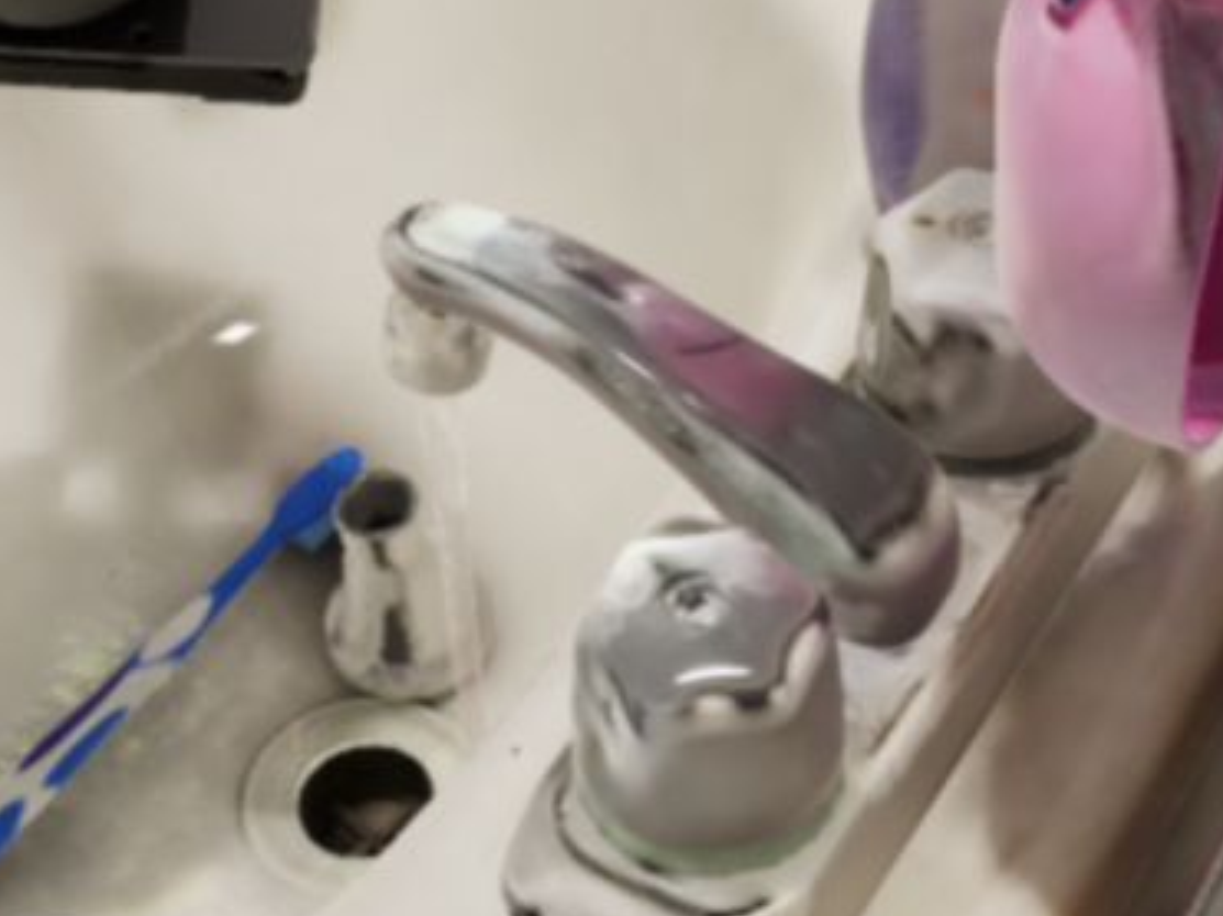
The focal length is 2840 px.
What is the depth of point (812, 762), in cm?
46.8
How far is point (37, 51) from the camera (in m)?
0.52
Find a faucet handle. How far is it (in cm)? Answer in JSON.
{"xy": [707, 667], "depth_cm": 45.4}
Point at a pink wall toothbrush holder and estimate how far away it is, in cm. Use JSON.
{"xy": [1092, 146], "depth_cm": 37.5}
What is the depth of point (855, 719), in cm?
49.5
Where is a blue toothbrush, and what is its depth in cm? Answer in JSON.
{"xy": [80, 733], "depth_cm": 68.6}
